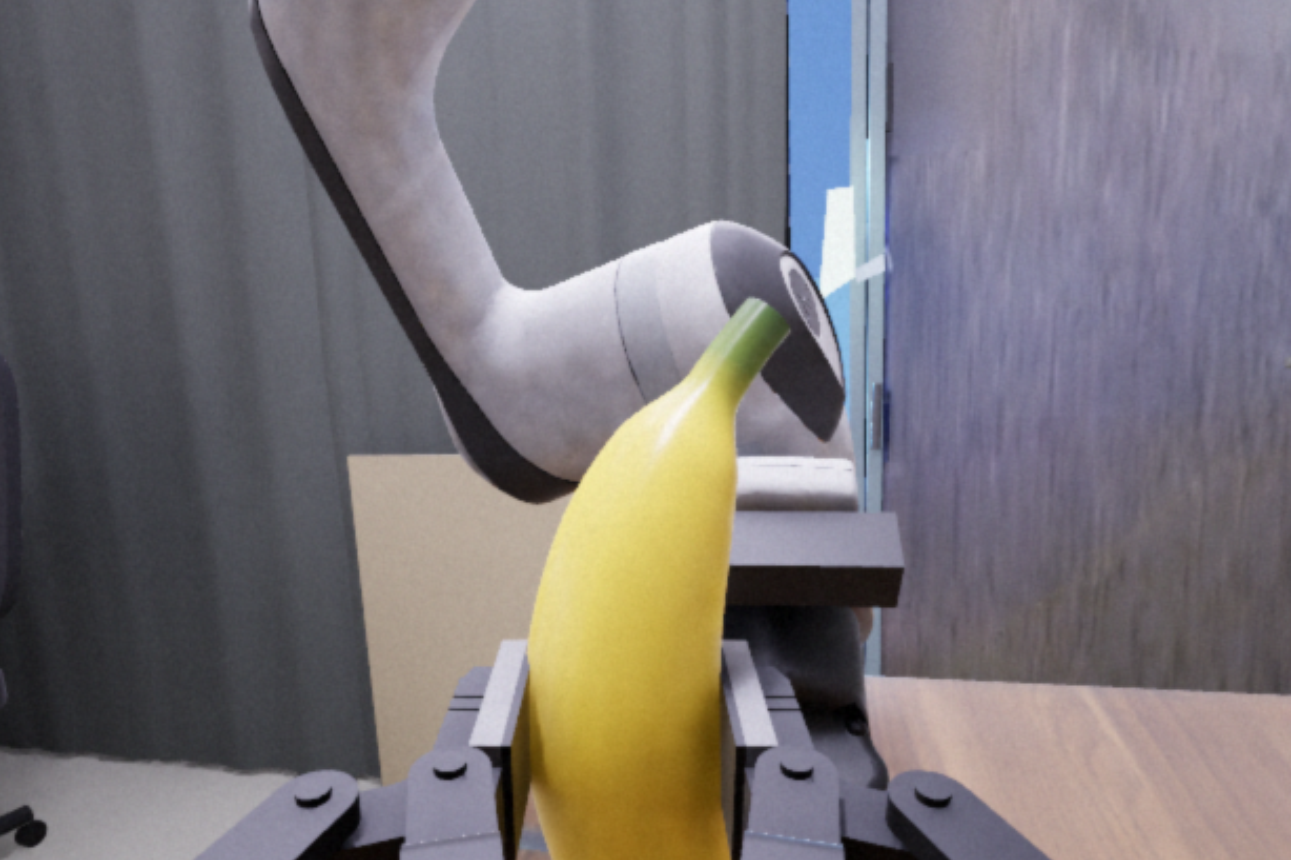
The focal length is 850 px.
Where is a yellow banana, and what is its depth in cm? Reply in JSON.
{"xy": [625, 709], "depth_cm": 14.2}
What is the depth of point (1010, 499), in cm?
171.6
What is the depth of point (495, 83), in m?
1.71
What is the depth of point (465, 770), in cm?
12.5
